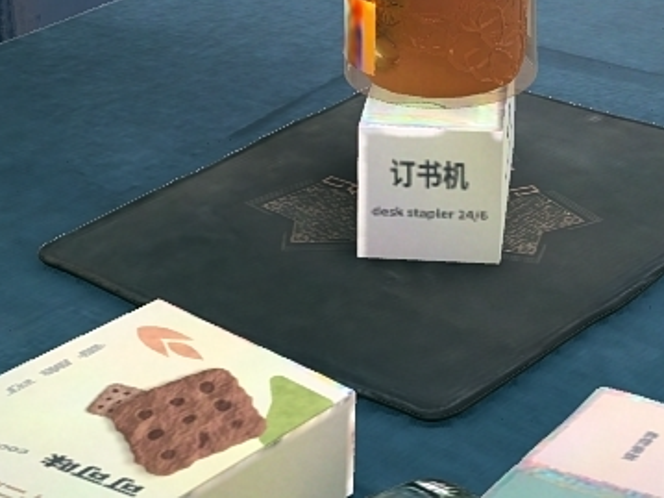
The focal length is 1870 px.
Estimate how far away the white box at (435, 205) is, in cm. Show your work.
Real size ≈ 6.3 cm
Edges: (435, 109), (435, 260)
Apparent size = 260 - 109 = 151 px
Depth = focal length × real size / apparent size = 1870 × 6.3 / 151 = 78.0 cm
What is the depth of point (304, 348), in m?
0.710
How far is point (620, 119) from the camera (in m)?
0.916
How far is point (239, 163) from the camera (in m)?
0.867
